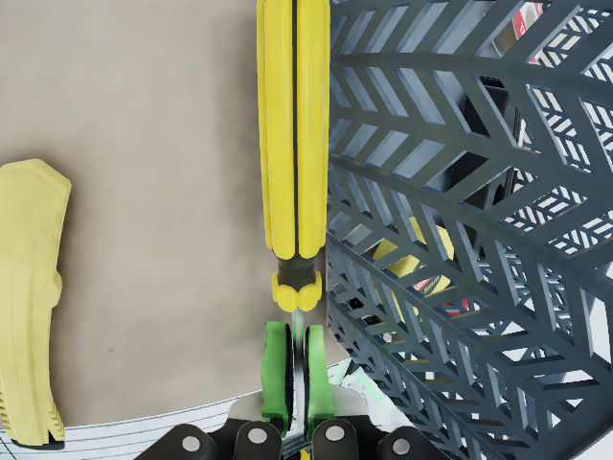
1. Looking at this photo, would you say point column 284, row 398 is nearer to the camera than point column 328, row 296?
Yep.
2. Looking at this photo, would you say point column 247, row 181 is nearer to the camera than the blue-grey basket at pixel column 399, row 158?
Nope.
3. Looking at this photo, would you say point column 166, row 411 is nearer to the camera than point column 213, row 112?
Nope.
4. Is point column 73, row 281 at less than 200 millimetres from the camera?
Yep.
5. How far would I have to move to get from point column 328, row 296 to the blue-grey basket at pixel column 399, row 158 in a straight line in mm?
85 millimetres.
6. I need to know: is point column 158, row 17 over 100 millimetres from the camera?
Nope.
